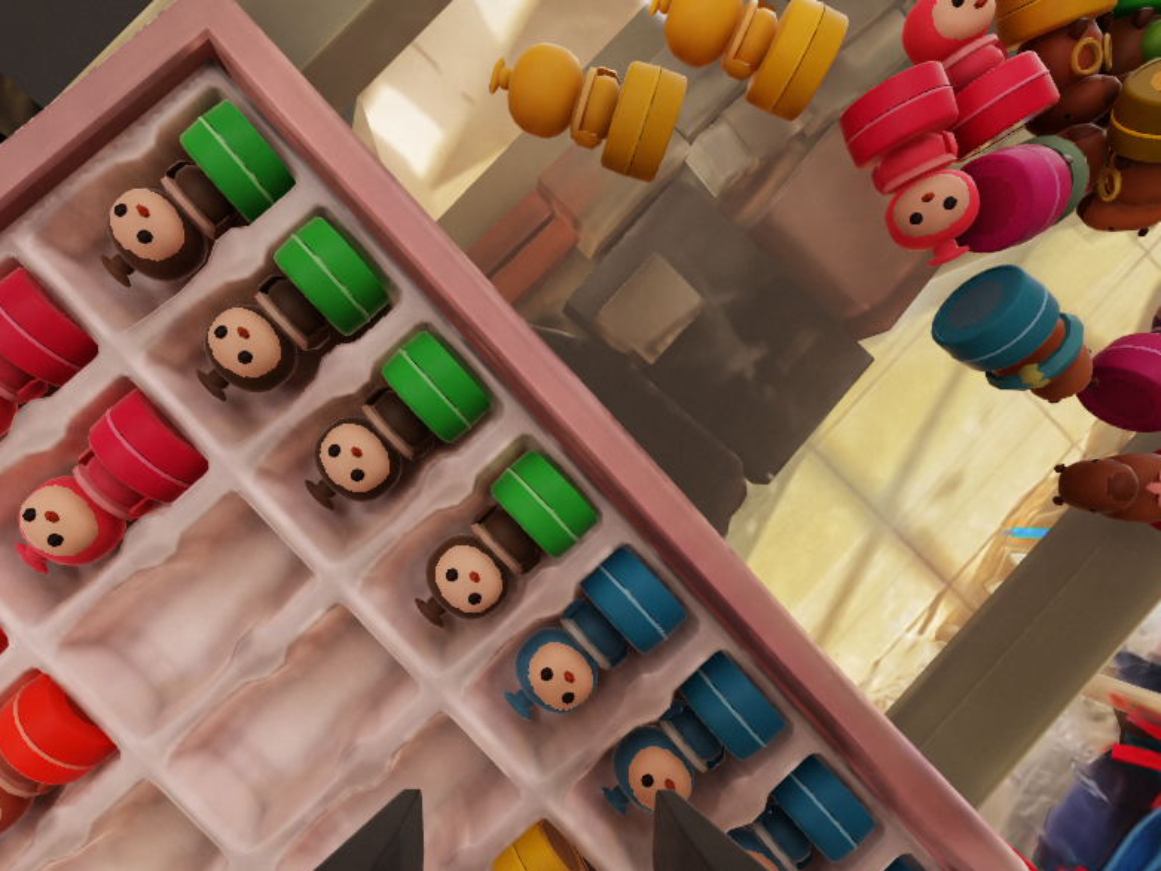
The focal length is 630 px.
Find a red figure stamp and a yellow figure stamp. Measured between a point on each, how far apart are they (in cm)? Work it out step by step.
Red figure stamp: pixel (940, 205), depth ≈ 14.2 cm
Yellow figure stamp: pixel (590, 109), depth ≈ 14.0 cm
Difference across the image ≈ 8.1 cm
Depth difference = 14.2 − 14.0 = 0.2 cm
Straight-line distance = √(difference across the image² + depth difference²) = √(8.1² + 0.2²) = 8.1 cm
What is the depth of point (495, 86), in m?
0.14
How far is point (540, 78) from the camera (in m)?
0.14
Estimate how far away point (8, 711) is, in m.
0.12
